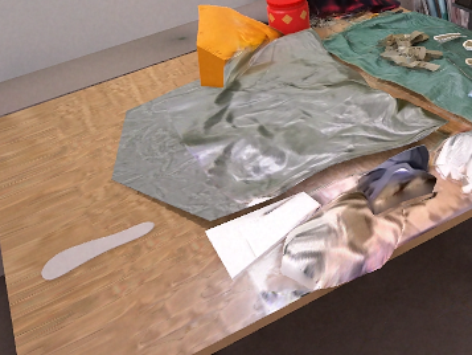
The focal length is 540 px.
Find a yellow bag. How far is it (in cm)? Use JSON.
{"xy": [224, 33], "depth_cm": 196.3}
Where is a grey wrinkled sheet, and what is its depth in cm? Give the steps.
Pixel: (311, 97)
Edges: (115, 181), (366, 82)
Apparent size = √((366 − 115)² + (181 − 82)²) = 270 px
True size ≈ 85.8 cm
Distance = focal length × true size ÷ apparent size = 540 × 85.8 ÷ 270 = 171.6 cm
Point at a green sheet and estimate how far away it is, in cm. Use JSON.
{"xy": [360, 44], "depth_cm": 212.9}
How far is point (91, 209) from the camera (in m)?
1.506
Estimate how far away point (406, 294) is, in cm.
200.7
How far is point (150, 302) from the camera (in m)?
1.220
